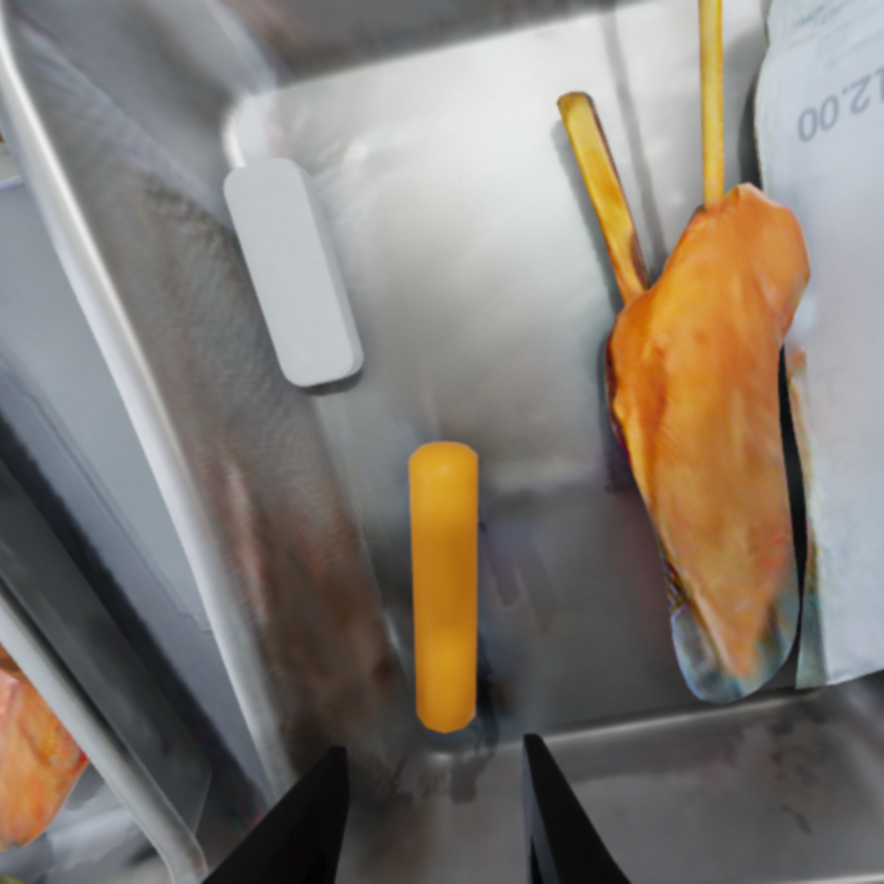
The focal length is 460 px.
Question: Is the spot at (161,476) found on the right side of the jaws from the camera's view? Write 1 for yes and 0 for no.
Answer: 0

Question: Tell me how far the end effector's fingertips are from the light grey block at pixel (280,252). Use centimeters. Roughly is fine.
Answer: 13 cm

Question: Figure out the distance from the fingertips to the skewered chicken at pixel (714,439). Use centimeters. Roughly is fine.
Answer: 10 cm

Question: Left of the end effector or right of it, where's the skewer at pixel (712,59)?
Answer: right

Question: How far ahead of the fingertips is the skewer at pixel (712,59), measured along the gripper's pointing direction? Use centimeters. Roughly is fine.
Answer: 3 cm

Question: How far is the sausage at pixel (445,470) from the end effector fingertips? Use centimeters. Roughly is fine.
Answer: 7 cm

Question: Distance from the jaw tips to the spot at (161,476) along the approach axis? Use centimeters. Roughly is fine.
Answer: 3 cm

